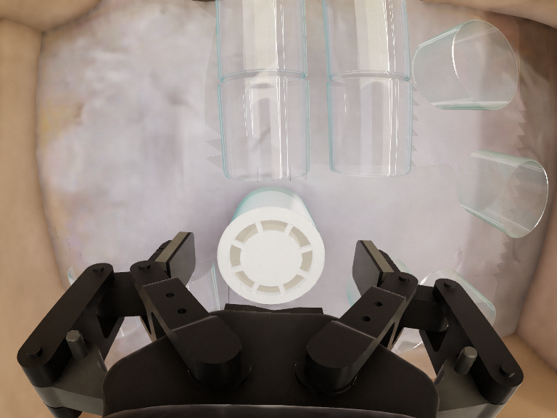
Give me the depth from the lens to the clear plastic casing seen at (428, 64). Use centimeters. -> Around 14.8 cm
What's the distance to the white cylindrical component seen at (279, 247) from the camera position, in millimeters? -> Around 148 mm
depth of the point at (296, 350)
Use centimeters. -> Around 6.8 cm
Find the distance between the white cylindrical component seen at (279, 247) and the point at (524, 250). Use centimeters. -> Around 26.3 cm
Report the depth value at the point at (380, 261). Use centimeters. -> Around 11.9 cm
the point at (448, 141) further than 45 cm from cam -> No
